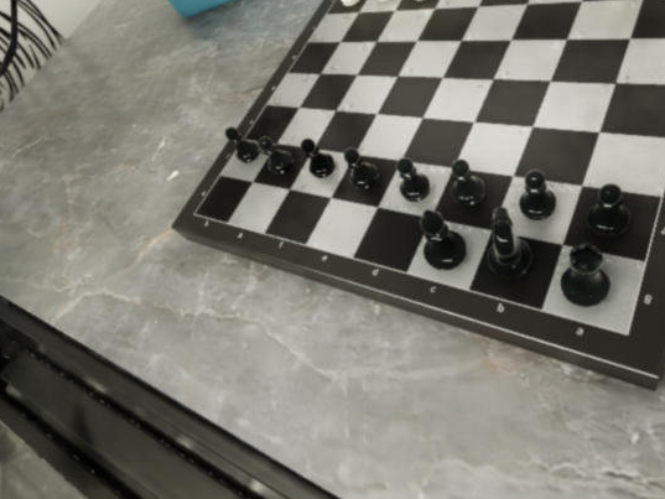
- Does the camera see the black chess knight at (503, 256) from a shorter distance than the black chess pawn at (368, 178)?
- yes
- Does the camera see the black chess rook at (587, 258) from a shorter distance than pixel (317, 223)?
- yes
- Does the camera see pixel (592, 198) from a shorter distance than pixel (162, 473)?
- yes
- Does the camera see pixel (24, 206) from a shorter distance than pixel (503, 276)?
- no
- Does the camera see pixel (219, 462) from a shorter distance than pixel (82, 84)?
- yes
